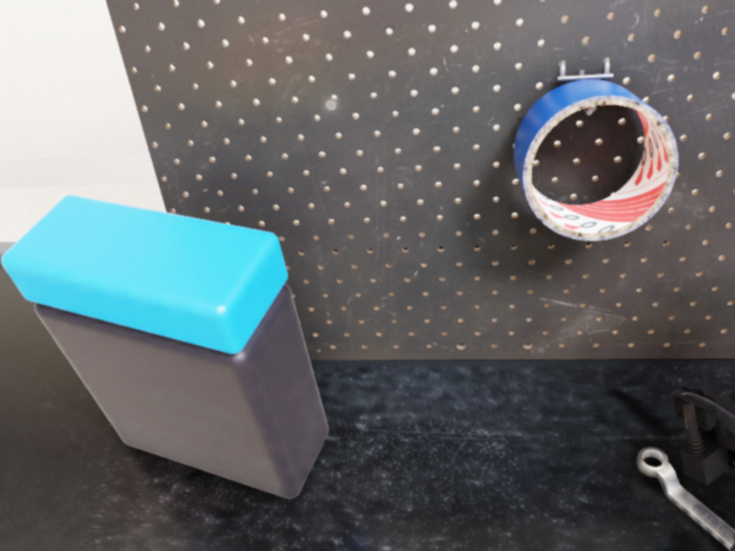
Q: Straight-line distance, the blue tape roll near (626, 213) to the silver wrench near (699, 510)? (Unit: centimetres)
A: ~19.3 cm
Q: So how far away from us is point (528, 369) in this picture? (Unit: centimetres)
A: ~52.6 cm
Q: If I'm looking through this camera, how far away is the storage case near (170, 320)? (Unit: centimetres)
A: ~35.2 cm
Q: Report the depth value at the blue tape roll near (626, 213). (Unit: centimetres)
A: ~40.1 cm
